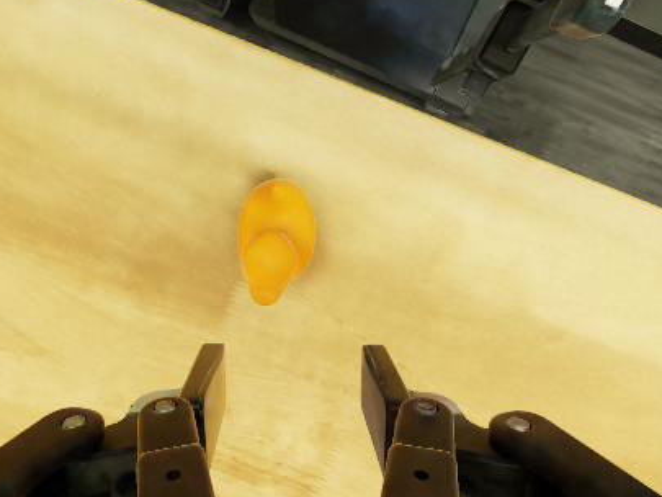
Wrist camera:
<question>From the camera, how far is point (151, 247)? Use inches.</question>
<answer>9.5 inches.</answer>
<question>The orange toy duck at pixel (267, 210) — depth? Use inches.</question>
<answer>8.4 inches.</answer>
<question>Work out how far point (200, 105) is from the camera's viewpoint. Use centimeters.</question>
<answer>22.7 centimeters.</answer>
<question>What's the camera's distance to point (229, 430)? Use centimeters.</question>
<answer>26.6 centimeters.</answer>
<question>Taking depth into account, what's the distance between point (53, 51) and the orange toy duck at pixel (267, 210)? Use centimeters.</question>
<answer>12.8 centimeters.</answer>
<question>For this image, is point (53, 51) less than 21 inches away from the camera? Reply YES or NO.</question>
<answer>YES.</answer>
